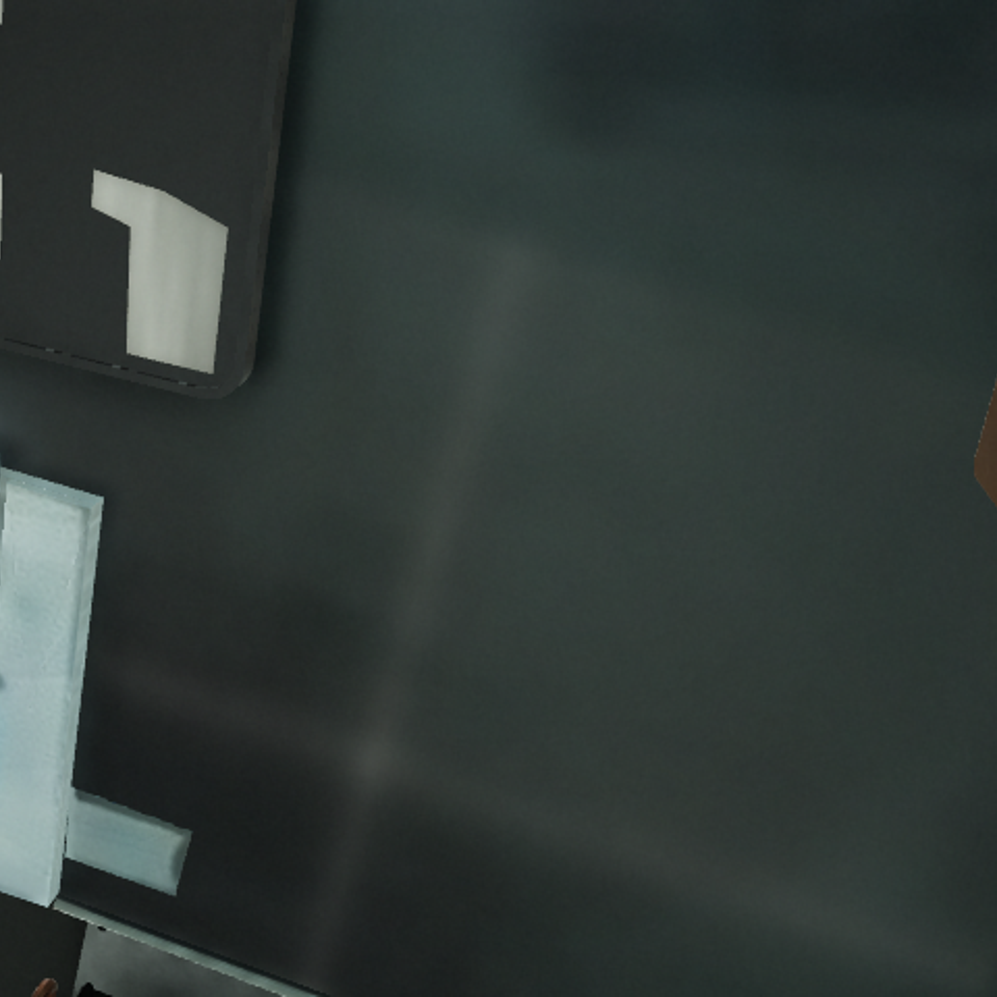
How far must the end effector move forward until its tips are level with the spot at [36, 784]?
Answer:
Roughly 14.4 centimeters.
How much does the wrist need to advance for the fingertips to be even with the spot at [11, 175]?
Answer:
15.7 centimeters in the pointing direction.
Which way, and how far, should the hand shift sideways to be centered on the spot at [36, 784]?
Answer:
9.7 centimeters left, more or less.
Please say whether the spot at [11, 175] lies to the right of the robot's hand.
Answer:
No
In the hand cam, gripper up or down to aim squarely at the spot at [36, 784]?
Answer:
Shift down, then it points at the spot at [36, 784].
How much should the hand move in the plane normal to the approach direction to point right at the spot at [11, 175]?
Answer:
The sideways and vertical offset from the gripper's axis to the spot at [11, 175] is 8.3 centimeters left and 3.4 centimeters down.
